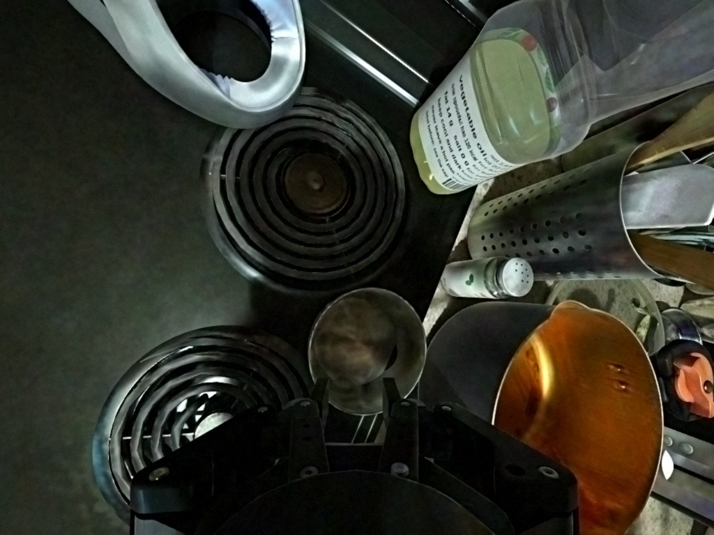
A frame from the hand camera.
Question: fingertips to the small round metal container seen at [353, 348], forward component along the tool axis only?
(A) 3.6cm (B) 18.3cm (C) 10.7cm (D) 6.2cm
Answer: (C) 10.7cm

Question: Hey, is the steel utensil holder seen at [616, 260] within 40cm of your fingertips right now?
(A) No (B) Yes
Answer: (B) Yes

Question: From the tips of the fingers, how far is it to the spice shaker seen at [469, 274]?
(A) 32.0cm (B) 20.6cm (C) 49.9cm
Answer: (B) 20.6cm

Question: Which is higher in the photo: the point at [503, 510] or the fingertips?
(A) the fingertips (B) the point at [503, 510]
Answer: (A) the fingertips

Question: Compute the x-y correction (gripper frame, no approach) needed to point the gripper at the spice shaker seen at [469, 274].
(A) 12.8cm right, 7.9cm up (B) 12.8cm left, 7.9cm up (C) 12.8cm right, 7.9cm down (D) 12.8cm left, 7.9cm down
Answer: (A) 12.8cm right, 7.9cm up

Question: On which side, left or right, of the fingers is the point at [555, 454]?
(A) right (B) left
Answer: (A) right

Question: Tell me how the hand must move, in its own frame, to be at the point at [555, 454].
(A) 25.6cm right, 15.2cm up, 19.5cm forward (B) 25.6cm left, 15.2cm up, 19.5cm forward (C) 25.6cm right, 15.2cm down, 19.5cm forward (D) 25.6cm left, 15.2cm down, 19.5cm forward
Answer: (C) 25.6cm right, 15.2cm down, 19.5cm forward

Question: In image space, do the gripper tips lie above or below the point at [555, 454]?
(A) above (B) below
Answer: (A) above

